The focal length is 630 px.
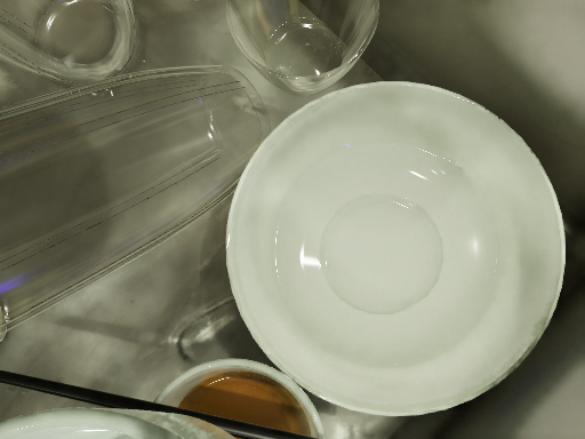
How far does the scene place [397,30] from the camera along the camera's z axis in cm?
35.8

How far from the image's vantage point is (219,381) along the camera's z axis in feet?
1.084

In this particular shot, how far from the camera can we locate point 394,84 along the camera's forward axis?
316mm

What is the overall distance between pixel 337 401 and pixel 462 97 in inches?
6.28

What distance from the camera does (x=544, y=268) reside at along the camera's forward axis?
317 millimetres

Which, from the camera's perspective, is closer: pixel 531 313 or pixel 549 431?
pixel 549 431

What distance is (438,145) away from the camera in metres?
0.352

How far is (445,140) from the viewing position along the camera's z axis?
0.348 m

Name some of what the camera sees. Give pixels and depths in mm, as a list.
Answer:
- white bowl (426, 269): 347 mm

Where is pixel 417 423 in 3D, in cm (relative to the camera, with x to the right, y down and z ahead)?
(7.0, 11.4, 35.3)

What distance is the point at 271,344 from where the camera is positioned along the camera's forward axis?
0.318 meters

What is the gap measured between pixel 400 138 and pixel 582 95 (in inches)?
4.00

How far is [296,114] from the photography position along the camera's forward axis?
31.6 cm

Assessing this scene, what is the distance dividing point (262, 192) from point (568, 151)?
0.521 ft

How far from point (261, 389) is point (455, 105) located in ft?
0.581

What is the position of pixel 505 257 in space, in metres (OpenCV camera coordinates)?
(0.116, 0.021, 0.343)

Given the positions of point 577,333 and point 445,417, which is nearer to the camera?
point 577,333

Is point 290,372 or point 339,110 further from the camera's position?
point 339,110
